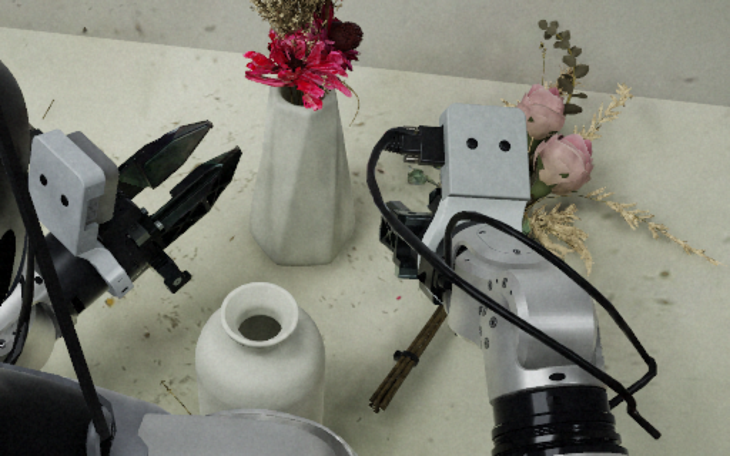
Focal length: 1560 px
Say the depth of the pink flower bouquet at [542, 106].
1.1m
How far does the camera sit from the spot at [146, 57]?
1.2m
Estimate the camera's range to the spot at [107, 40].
1.2m
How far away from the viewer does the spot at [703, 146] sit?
1.2m
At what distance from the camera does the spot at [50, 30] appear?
1.2m
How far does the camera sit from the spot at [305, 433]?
0.7m
